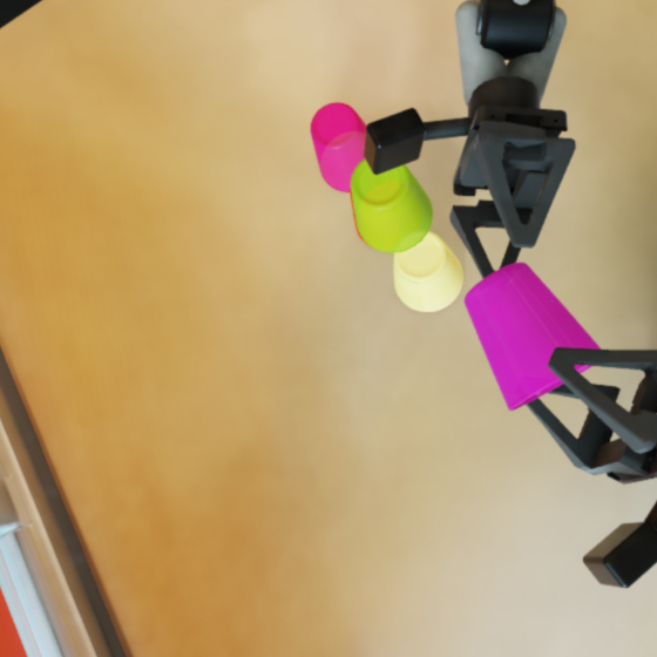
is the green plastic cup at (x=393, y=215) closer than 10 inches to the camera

no

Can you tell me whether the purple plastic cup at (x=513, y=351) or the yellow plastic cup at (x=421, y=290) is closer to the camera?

purple plastic cup

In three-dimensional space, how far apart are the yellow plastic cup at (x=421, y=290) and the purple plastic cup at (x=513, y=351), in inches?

9.3

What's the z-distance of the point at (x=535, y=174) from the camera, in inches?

19.5

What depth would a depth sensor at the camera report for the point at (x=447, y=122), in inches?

20.2

